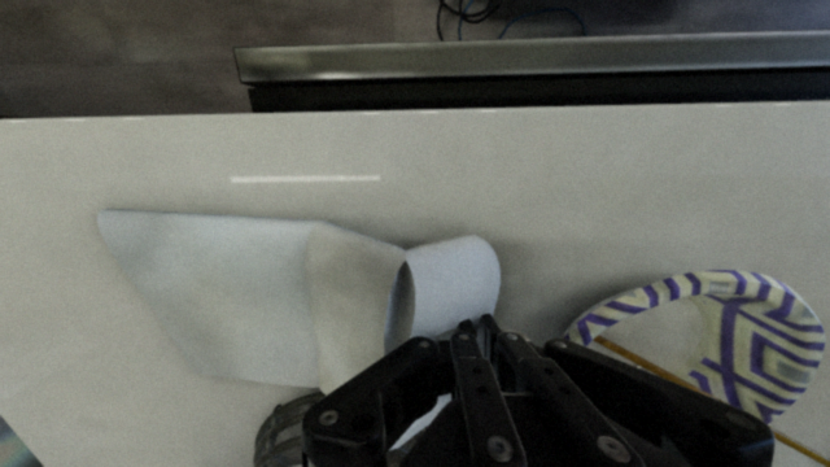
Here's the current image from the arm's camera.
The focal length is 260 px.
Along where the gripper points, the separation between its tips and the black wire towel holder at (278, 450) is 1.3 cm.
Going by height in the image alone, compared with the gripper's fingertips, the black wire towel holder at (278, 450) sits lower.
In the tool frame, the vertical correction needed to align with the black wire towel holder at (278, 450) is 10.3 cm down.
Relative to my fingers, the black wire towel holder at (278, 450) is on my left.
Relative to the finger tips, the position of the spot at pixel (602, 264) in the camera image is higher.
